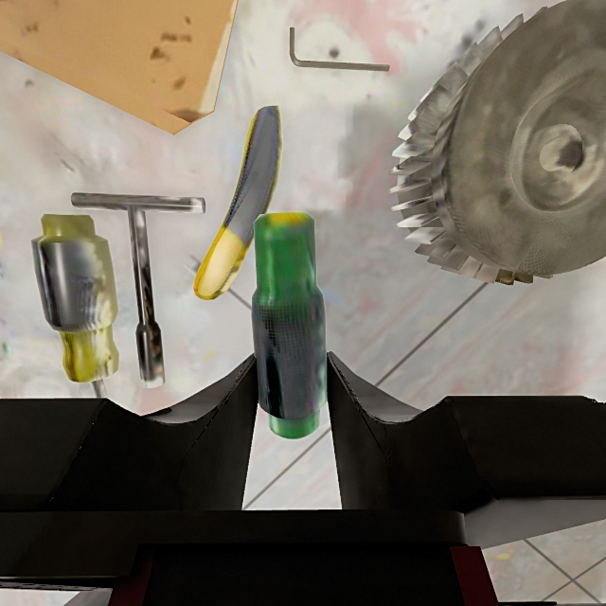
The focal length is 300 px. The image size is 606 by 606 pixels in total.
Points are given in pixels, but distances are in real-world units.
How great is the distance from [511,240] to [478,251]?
1.5 centimetres

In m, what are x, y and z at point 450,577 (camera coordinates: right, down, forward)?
(0.012, 0.023, 0.025)

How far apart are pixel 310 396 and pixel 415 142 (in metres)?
0.139

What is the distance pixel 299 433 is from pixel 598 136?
7.97 inches

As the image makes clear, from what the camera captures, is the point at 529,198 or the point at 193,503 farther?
the point at 529,198

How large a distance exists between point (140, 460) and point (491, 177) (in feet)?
0.535

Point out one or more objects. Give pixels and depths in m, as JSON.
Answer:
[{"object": "hex key", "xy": [336, 64], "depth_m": 0.177}]

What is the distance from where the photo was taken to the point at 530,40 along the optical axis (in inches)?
4.85

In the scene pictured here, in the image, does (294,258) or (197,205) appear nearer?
(294,258)

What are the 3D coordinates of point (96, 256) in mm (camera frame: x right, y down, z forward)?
(-123, -28, 180)

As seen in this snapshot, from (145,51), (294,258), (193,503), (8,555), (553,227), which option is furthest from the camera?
(145,51)

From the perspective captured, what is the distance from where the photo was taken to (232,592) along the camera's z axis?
0.025m

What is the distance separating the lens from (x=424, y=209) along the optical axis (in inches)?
6.97

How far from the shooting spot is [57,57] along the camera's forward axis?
0.569 feet

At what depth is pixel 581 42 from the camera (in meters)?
0.124

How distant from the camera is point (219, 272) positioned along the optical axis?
19.2cm

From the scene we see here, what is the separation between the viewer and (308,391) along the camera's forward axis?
130 mm

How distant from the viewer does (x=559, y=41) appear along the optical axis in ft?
0.406
